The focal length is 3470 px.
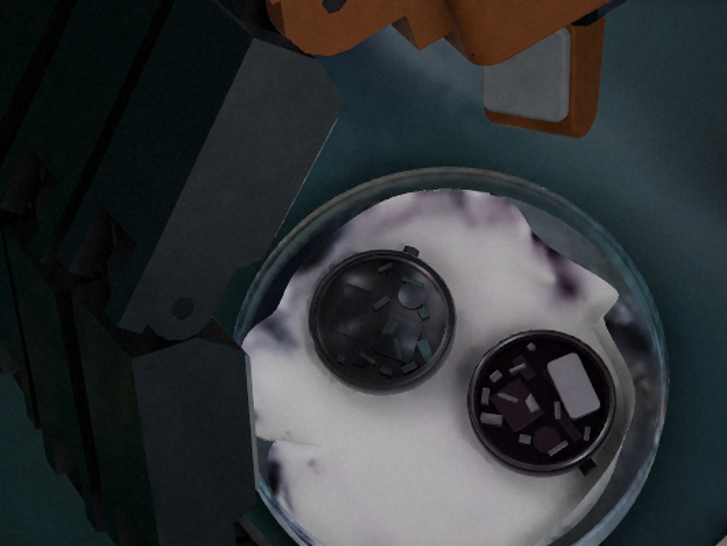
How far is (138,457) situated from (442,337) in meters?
0.251

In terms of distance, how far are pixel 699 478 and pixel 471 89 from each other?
128mm

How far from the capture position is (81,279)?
28.05 inches

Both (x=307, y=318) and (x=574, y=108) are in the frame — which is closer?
(x=574, y=108)

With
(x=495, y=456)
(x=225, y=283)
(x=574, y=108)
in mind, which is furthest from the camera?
(x=495, y=456)

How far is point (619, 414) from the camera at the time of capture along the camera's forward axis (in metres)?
0.934

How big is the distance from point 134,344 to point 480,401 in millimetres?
261

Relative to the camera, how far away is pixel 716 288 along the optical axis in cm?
95.2

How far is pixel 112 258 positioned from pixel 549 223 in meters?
0.283

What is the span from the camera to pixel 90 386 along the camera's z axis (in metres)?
0.710

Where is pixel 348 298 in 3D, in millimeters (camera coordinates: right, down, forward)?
(-4, 7, 940)

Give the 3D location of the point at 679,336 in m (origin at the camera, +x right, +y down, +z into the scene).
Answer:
(0.086, 0.017, 0.948)

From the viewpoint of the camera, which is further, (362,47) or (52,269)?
(362,47)

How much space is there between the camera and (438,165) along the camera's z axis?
0.966 meters

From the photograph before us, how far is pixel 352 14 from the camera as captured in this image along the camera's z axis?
664 millimetres

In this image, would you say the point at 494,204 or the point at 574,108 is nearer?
the point at 574,108

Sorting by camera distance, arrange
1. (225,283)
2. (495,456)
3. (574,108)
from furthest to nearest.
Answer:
1. (495,456)
2. (574,108)
3. (225,283)

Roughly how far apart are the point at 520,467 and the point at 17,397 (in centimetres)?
14.0

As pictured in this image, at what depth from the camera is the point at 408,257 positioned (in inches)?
36.97

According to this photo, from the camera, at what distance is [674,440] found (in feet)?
3.081

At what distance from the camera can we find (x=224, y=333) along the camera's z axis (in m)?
0.693

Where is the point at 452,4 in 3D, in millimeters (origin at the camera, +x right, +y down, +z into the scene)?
(17, -52, 670)

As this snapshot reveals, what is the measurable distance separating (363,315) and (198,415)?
9.86 inches
